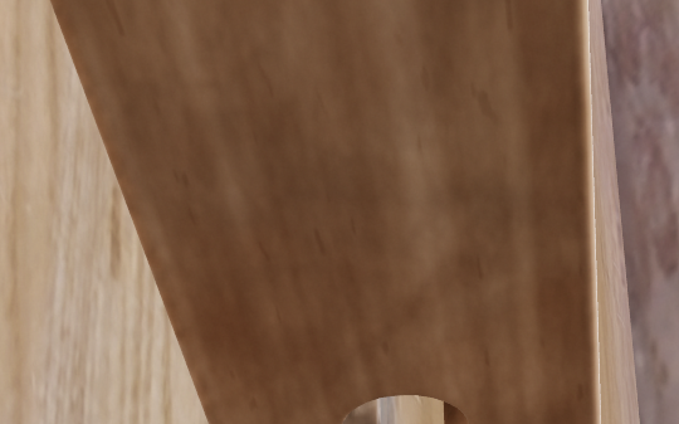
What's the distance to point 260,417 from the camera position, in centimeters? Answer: 17.6 cm
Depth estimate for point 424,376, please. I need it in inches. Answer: 6.7 in
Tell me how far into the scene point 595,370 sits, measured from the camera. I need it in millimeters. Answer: 169 mm
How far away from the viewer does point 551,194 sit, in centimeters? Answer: 14.8 cm
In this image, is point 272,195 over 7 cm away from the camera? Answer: Yes
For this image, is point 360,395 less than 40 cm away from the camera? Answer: Yes
